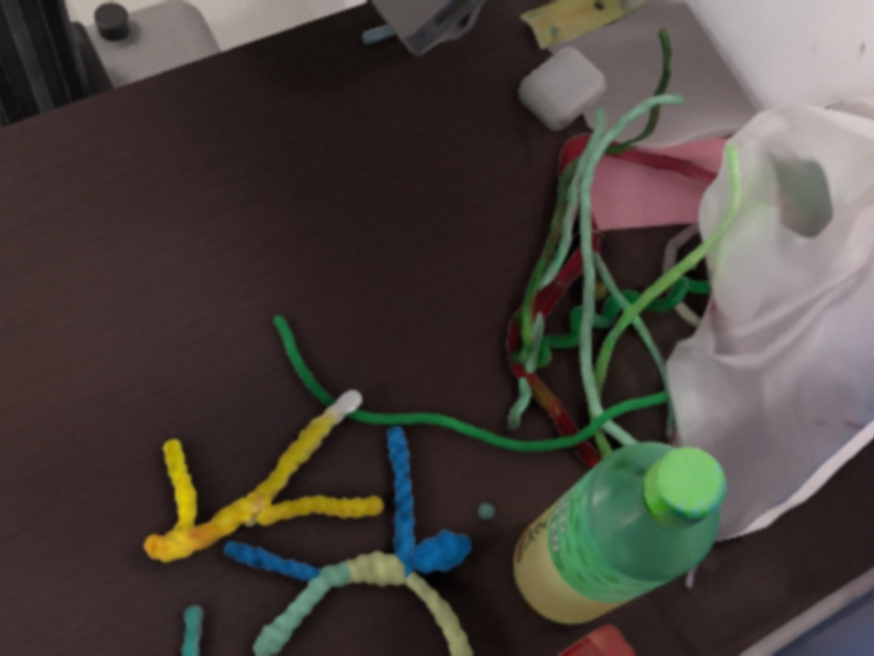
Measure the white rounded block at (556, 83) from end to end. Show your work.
Actual span ≈ 4.2 cm
Edges: (540, 67), (584, 111)
Span in the image = √((584 − 540)² + (111 − 67)²) = 62 px
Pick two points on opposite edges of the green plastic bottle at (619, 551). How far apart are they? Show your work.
Actual span ≈ 5.9 cm
Edges: (572, 486), (648, 591)
Span in the image = √((648 − 572)² + (591 − 486)²) = 130 px
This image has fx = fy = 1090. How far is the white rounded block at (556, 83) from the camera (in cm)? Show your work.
Distance = focal length × actual span ÷ span in the image = 1090 × 4.2 ÷ 62 = 73.8 cm
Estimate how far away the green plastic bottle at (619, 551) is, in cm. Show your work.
Distance = focal length × actual span ÷ span in the image = 1090 × 5.9 ÷ 130 = 49.5 cm
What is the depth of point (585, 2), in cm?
78.3
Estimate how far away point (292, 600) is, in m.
0.60
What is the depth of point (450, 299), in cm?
68.1
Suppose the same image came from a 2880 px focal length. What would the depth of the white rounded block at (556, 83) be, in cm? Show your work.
Distance = focal length × actual span ÷ span in the image = 2880 × 4.2 ÷ 62 = 195.1 cm
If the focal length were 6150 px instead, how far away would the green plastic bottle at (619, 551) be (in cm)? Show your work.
Distance = focal length × actual span ÷ span in the image = 6150 × 5.9 ÷ 130 = 279.1 cm
